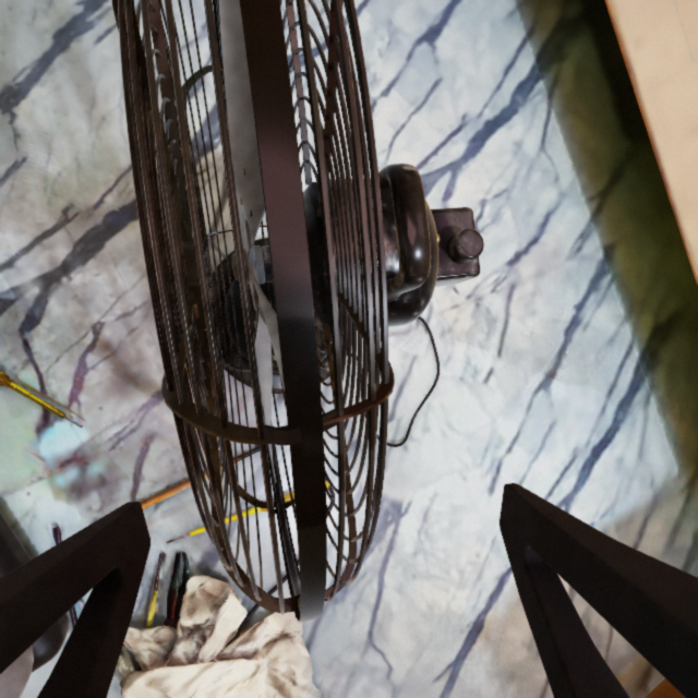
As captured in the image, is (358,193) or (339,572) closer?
(358,193)

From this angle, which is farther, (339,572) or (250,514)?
(250,514)

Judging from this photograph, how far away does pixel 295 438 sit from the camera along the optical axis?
12.6 centimetres

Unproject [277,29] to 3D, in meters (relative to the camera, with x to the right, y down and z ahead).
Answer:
(-0.017, -0.077, 0.109)

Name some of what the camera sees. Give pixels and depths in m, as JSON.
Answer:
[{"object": "black table fan", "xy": [317, 253], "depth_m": 0.297}, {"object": "black wire fan cage", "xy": [181, 310], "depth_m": 0.134}]

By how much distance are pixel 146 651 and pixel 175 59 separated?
0.675 metres

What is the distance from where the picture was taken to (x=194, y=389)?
141mm

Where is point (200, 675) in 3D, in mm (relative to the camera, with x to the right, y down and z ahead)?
(-185, 406, 559)

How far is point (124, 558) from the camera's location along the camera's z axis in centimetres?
10.1

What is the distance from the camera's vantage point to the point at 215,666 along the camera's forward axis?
56.6 cm

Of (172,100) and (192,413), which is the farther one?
(172,100)

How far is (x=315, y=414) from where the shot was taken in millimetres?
125

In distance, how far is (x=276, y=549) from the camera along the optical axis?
0.519 feet

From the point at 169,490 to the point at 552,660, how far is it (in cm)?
59.6

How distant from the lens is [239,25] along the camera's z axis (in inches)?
9.06

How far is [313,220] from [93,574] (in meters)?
0.249

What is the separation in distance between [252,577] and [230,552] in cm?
1.4

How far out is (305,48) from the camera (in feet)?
0.379
